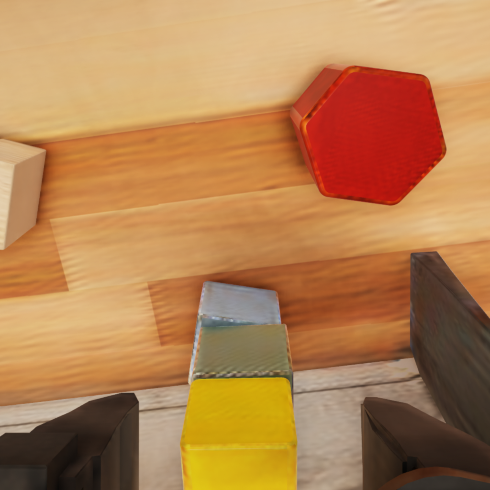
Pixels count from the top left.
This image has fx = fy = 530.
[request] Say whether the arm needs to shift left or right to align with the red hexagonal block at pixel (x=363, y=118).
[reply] right
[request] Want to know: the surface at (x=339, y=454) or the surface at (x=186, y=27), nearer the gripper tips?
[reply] the surface at (x=339, y=454)
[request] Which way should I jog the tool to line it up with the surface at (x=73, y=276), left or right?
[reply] left
